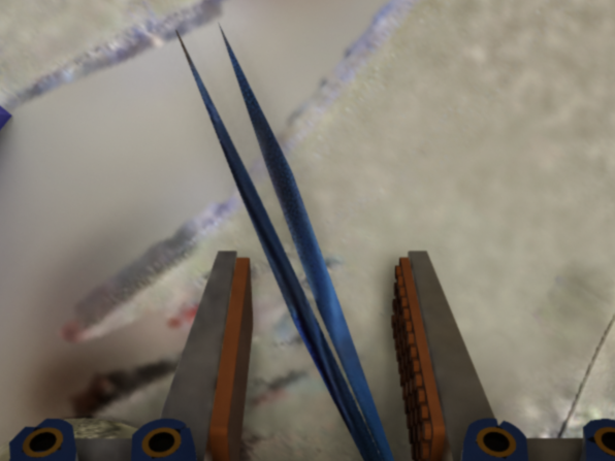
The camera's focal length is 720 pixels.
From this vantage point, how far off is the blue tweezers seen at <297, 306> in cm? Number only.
19.2
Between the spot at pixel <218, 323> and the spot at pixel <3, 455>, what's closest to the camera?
spot at pixel <218, 323>
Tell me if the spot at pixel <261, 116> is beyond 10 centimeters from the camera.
yes
